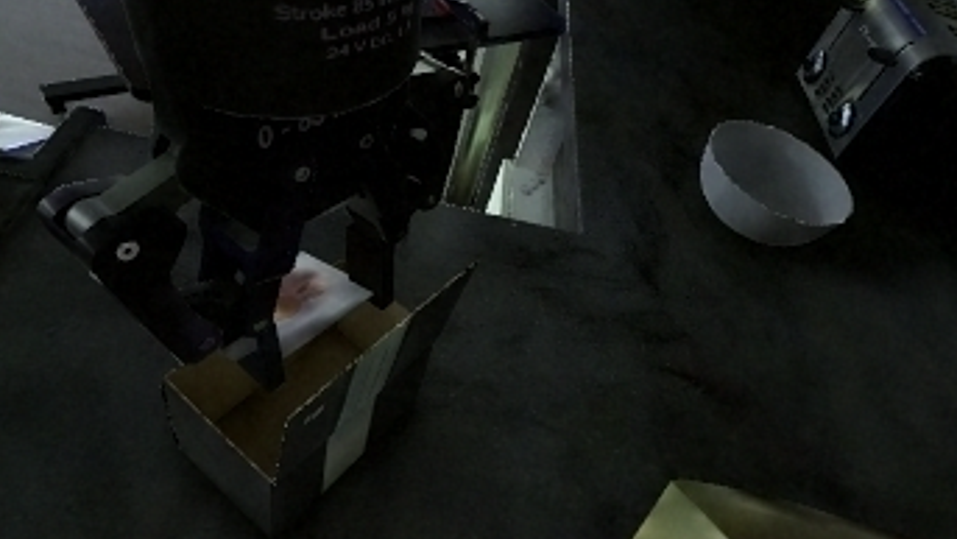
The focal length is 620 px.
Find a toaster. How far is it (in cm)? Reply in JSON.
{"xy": [919, 135], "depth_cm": 77.6}
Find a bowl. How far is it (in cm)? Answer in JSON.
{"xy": [788, 196], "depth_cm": 75.1}
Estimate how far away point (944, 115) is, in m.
0.753
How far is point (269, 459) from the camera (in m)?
0.394
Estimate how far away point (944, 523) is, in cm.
51.1
